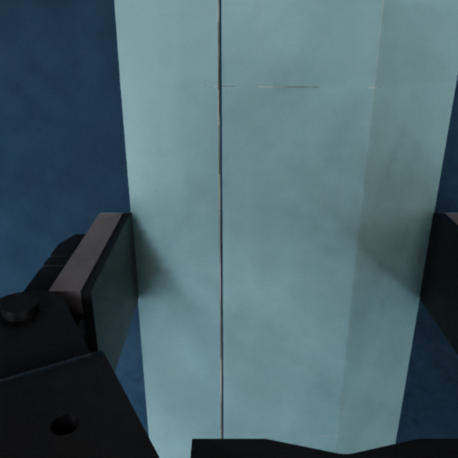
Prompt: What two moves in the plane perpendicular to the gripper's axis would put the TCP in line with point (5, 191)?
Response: 100 millimeters left; 15 millimeters down

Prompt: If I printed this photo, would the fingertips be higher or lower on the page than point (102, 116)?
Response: lower

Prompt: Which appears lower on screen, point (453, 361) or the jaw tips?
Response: point (453, 361)

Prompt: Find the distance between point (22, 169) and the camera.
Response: 200 millimeters

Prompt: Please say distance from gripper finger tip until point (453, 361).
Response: 156 millimeters

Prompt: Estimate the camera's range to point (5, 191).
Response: 203 millimeters

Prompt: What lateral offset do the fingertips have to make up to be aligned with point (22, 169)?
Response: 92 millimeters left

